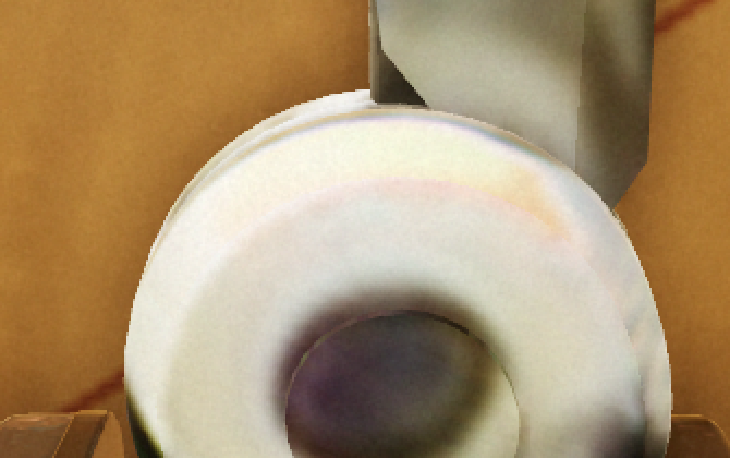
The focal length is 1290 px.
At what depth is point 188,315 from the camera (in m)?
0.064

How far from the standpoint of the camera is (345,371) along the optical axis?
6.4 cm

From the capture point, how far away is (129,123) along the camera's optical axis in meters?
0.088

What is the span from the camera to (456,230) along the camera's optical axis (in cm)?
6.2

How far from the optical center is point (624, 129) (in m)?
0.068

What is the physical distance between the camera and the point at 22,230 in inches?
3.57

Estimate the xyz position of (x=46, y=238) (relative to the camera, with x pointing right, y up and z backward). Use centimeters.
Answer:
(-2.2, -0.1, -9.1)

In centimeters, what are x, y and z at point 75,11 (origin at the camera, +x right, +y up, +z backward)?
(-1.9, 1.5, -8.6)

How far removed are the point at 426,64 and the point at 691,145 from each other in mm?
30

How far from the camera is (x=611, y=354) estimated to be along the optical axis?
0.210ft

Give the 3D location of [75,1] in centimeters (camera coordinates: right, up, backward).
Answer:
(-1.9, 1.5, -8.6)

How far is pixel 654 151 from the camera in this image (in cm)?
8.9

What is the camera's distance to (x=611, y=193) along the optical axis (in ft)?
0.225
